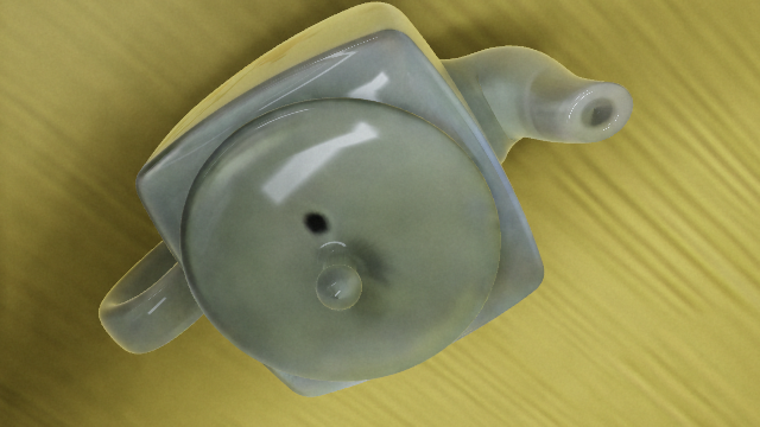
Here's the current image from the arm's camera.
How wide is the teapot lid where the fingers would close on it? Round it. Spell it out. Answer: Six centimetres
If I'm looking through this camera, how far away is the teapot lid? Round it. Spell it out. Answer: Fifteen centimetres
